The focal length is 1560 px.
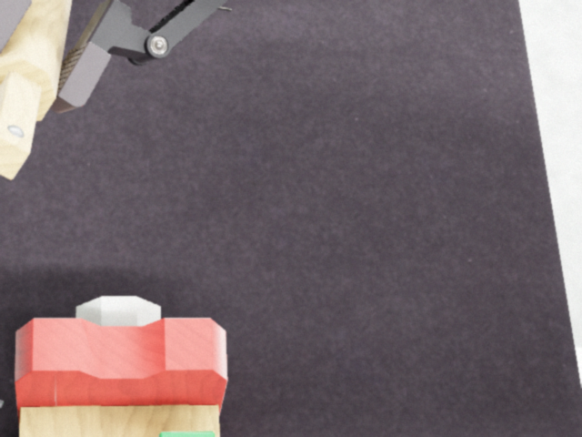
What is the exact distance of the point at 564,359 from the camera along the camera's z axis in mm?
547

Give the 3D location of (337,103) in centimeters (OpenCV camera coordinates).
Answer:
(1.7, -4.3, 58.4)

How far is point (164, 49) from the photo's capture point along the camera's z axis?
1.446 ft

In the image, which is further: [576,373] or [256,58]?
[256,58]

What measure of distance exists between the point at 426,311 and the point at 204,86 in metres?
0.118

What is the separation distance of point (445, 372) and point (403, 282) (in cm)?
3.6

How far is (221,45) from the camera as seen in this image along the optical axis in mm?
589

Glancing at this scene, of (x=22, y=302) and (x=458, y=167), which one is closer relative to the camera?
(x=22, y=302)

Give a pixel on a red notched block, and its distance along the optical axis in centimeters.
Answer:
(154, 366), 44.0 centimeters

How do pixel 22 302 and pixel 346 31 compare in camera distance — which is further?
pixel 346 31

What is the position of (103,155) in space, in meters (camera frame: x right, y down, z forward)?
(-0.067, -0.023, 0.561)

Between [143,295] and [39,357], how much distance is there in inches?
4.21

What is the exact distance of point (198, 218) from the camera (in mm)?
555

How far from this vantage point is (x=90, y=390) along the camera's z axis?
0.447 m

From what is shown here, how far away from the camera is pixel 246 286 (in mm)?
545

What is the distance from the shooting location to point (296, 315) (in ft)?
1.778

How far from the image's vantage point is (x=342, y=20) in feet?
1.972

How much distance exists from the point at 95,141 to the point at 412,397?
146 mm
